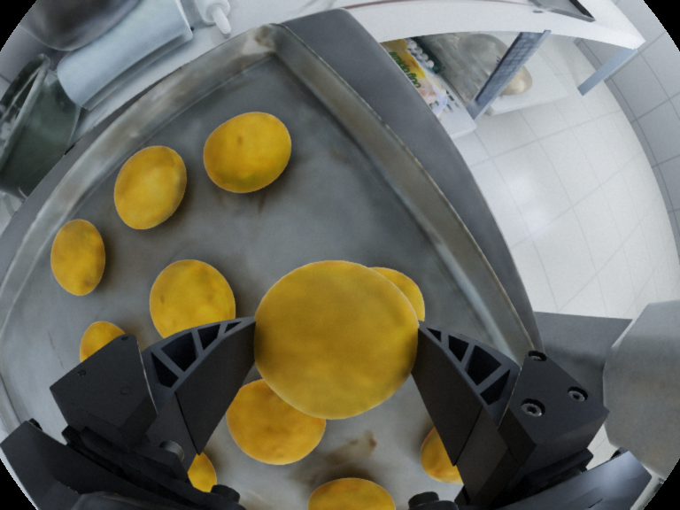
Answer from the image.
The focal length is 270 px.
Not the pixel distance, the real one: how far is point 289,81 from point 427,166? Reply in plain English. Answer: Point 289,81 and point 427,166 sit about 14.7 centimetres from each other.
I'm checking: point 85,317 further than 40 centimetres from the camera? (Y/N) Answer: N
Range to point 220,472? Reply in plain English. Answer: The camera sees point 220,472 at a depth of 17.4 centimetres.
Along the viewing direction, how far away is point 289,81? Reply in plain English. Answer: Point 289,81 sits 21.4 centimetres from the camera.
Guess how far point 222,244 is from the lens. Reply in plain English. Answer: In this image, the depth of point 222,244 is roughly 19.6 centimetres.
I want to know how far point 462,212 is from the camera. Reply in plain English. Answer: From the lens, point 462,212 is about 20.7 centimetres away.
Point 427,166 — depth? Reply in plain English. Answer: The camera sees point 427,166 at a depth of 21.0 centimetres.
